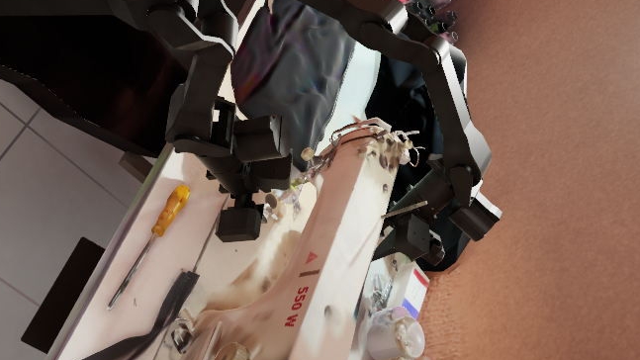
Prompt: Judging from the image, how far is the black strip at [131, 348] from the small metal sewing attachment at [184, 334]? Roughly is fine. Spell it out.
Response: nine centimetres

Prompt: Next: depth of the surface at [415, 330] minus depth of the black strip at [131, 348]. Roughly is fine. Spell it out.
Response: thirty-two centimetres

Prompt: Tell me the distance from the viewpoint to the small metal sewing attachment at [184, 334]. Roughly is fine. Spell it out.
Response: one hundred centimetres

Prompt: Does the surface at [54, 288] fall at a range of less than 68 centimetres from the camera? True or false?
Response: false

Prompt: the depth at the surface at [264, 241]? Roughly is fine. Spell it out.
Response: one hundred sixteen centimetres

